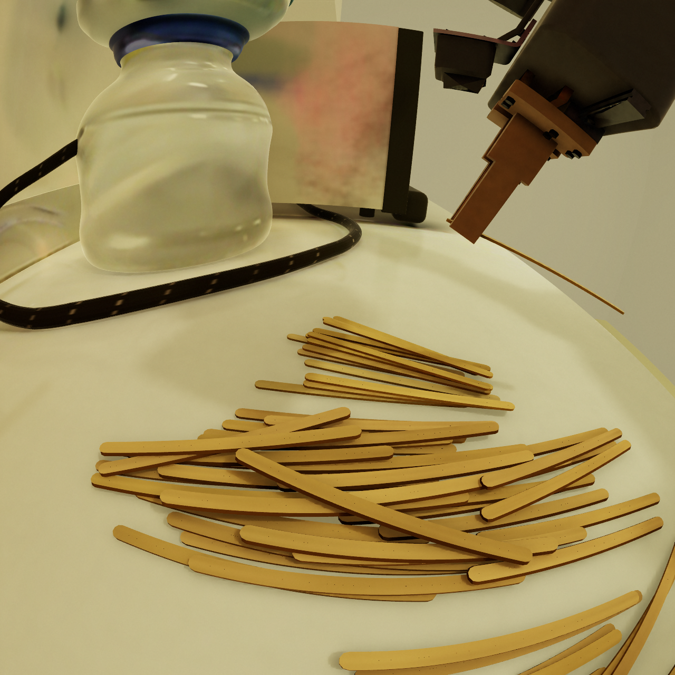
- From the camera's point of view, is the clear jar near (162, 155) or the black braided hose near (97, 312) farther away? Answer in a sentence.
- Between the black braided hose near (97, 312) and the clear jar near (162, 155), the object deeper in the scene is the clear jar.
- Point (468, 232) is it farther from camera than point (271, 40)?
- No.
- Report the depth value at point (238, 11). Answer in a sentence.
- Point (238, 11) is at a depth of 0.223m.
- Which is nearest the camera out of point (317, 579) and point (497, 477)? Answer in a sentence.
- Depth-wise, of point (317, 579) and point (497, 477), the nearer is point (317, 579).
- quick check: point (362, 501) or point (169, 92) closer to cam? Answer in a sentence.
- In this photo, of point (362, 501) and point (169, 92), the one closer to the camera is point (362, 501).
